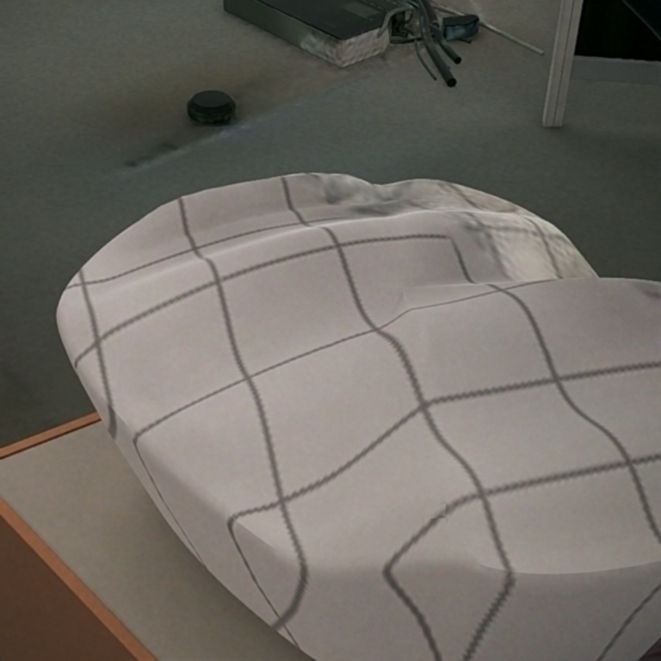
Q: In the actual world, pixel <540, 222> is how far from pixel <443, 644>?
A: ~0.189 m
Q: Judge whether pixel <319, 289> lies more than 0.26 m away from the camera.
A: Yes
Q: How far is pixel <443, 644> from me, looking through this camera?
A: Around 0.344 m.
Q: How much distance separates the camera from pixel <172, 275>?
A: Its depth is about 0.416 m.
